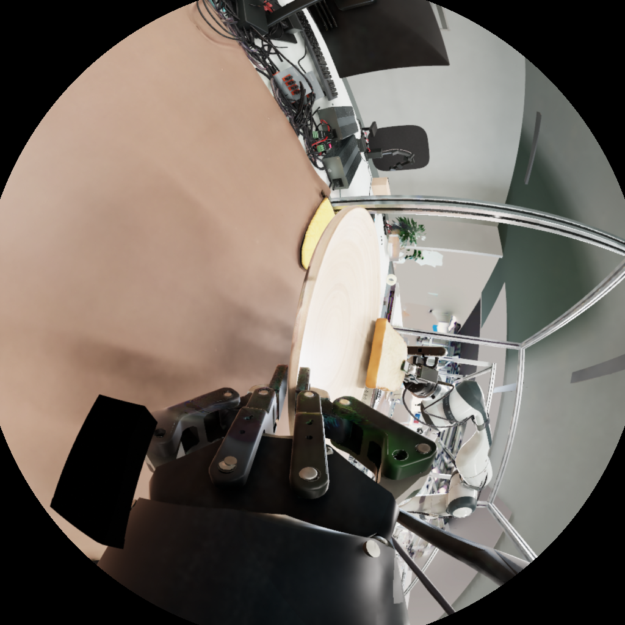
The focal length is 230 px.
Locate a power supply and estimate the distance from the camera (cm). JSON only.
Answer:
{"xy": [337, 161], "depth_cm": 58.5}

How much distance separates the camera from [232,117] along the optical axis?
0.281 metres

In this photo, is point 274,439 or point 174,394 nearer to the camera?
point 274,439

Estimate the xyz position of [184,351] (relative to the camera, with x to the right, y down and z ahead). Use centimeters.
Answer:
(-18.5, 5.7, 29.3)

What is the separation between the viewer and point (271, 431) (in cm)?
10.2

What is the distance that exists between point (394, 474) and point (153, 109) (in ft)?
1.364

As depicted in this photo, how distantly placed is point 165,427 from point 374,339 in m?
0.333

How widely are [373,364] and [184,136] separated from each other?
0.452 metres

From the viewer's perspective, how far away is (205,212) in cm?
29.3

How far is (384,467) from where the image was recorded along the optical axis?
6.8 centimetres

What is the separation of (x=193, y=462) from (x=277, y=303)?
17.09 inches

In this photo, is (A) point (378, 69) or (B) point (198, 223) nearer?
(B) point (198, 223)

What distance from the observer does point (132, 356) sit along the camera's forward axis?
218mm

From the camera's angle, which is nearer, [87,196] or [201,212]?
[87,196]

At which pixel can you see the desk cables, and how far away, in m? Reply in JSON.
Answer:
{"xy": [303, 113], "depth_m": 0.445}

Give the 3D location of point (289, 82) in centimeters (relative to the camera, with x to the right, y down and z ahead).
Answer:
(-5.4, -54.0, 34.0)

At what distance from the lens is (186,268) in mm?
282

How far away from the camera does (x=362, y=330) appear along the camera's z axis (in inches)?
14.64

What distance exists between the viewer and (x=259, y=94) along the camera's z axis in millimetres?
311
